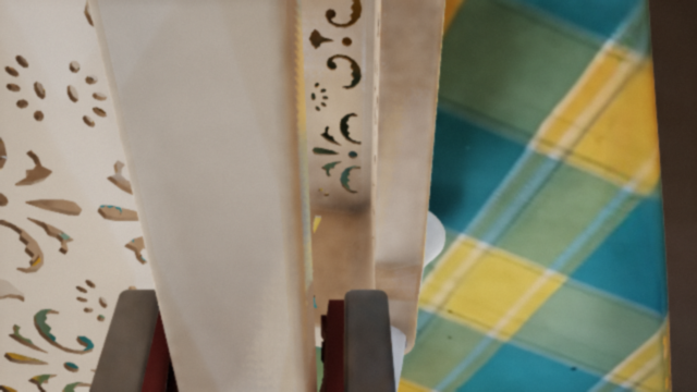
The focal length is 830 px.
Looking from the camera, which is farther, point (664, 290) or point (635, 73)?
point (664, 290)

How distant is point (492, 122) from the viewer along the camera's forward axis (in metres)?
0.289

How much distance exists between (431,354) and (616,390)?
8.3cm

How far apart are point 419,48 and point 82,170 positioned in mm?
108

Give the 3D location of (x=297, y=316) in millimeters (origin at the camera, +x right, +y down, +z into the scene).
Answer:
(-5, 12, 81)

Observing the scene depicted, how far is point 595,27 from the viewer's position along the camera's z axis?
0.259 m

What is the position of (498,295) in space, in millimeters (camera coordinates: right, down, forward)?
(62, 41, 344)

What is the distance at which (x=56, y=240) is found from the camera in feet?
0.460

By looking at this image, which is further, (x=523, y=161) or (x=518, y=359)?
(x=518, y=359)

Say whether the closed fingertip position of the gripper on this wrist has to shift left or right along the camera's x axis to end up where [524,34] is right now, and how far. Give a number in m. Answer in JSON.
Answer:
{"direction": "right", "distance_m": 0.068}

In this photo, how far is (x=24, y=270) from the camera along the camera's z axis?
0.148 m

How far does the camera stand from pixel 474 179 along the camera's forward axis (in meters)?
0.307

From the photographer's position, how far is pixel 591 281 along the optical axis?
329 mm

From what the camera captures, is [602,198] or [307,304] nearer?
[307,304]

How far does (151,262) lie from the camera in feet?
0.263

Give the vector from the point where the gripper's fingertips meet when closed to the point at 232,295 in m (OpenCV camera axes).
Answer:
(0.001, -0.009, -0.030)

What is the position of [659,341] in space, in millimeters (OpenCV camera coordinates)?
(129, 60, 344)

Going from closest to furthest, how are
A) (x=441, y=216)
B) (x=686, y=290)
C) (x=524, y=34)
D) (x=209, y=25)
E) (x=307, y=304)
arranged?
(x=209, y=25)
(x=307, y=304)
(x=524, y=34)
(x=441, y=216)
(x=686, y=290)

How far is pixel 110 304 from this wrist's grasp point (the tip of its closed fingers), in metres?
0.049

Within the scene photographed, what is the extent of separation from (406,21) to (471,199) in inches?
4.73

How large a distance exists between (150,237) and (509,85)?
217mm

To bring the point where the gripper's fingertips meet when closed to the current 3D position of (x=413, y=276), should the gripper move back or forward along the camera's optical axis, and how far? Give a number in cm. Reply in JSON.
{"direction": "forward", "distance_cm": 15.1}

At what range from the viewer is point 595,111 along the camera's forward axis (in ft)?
0.915

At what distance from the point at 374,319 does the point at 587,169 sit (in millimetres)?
211

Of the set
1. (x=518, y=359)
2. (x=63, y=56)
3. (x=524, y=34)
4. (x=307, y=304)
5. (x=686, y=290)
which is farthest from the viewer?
(x=686, y=290)

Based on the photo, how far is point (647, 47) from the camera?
262 mm
